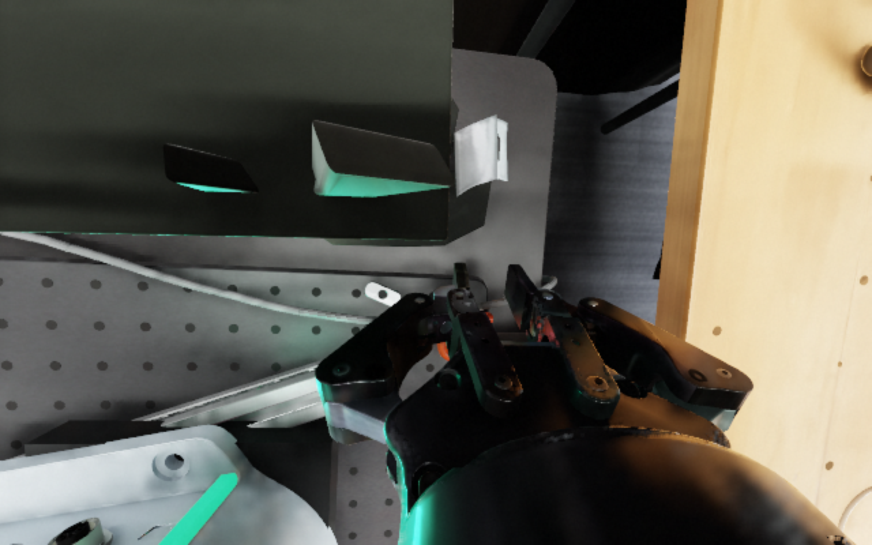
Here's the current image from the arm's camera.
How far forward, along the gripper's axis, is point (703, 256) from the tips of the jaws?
About 3.5cm
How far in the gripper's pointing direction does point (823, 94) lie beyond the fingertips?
About 7.9cm
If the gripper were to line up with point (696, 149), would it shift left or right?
Right
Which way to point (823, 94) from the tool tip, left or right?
Right
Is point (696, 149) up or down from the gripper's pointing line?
Up
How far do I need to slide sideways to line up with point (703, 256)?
16.5cm right
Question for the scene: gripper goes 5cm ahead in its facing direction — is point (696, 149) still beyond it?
Yes
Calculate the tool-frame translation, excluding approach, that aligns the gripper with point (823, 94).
24.7cm right / 10.9cm up
